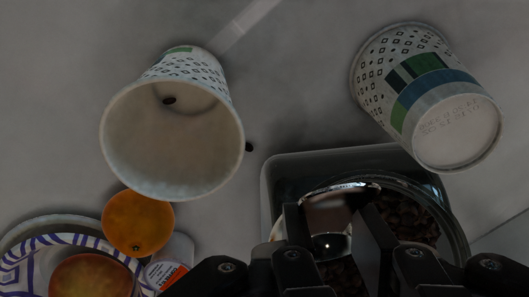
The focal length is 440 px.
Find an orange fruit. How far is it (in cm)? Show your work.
Pixel: (143, 215)
Endpoints: (102, 212), (170, 236)
Size in pixels = √((170 - 102)² + (236 - 212)²) = 72 px
Physical size ≈ 6.4 cm
Distance from the camera = focal length · physical size / size in pixels = 440 · 6.4 / 72 = 39.1 cm
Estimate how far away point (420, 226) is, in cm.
33.3
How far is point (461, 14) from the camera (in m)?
0.355
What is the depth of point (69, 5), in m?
0.334
